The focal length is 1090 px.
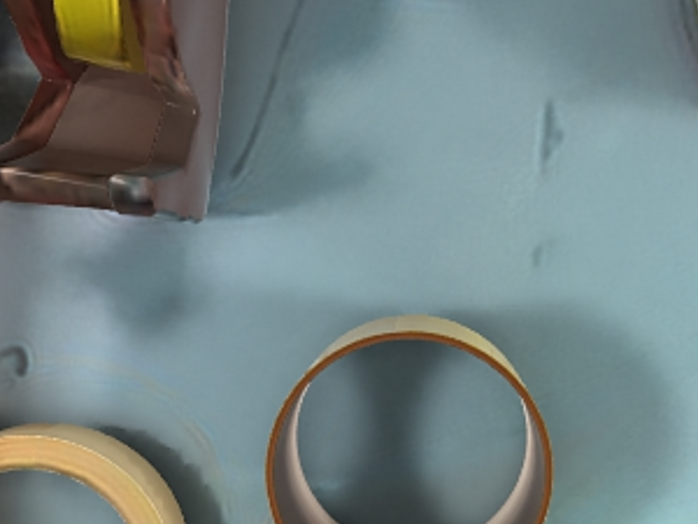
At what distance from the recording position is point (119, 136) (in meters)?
0.35

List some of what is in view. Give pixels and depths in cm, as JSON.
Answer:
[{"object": "beige masking tape roll", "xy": [145, 511], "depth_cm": 37.3}]

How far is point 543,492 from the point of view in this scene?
1.075 feet

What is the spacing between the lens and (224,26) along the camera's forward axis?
1.256ft

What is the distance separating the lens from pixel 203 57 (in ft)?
1.16

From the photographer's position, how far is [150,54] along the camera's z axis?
1.059 feet
